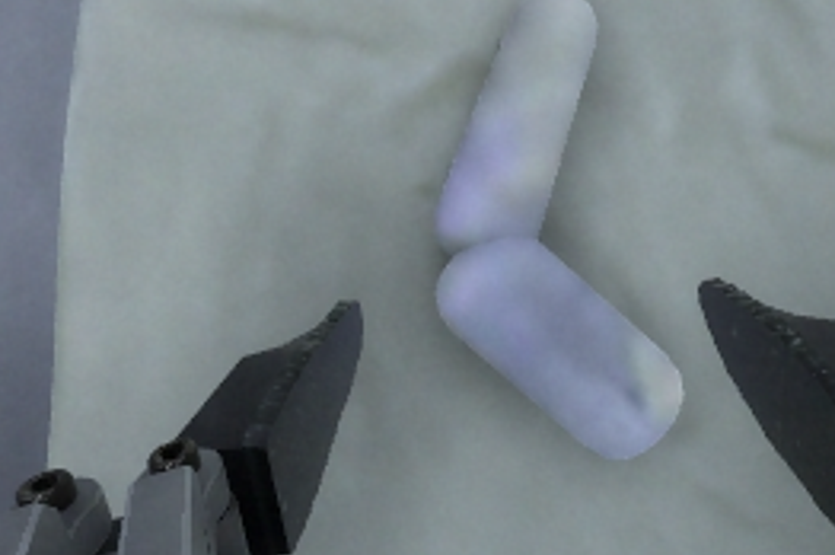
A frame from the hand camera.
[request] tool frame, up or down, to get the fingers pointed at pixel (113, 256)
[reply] down
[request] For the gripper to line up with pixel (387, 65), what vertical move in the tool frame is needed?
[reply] 54 mm up
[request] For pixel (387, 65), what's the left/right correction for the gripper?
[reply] 52 mm left
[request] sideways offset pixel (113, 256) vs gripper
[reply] 172 mm left
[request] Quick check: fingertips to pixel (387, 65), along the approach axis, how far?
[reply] 131 mm
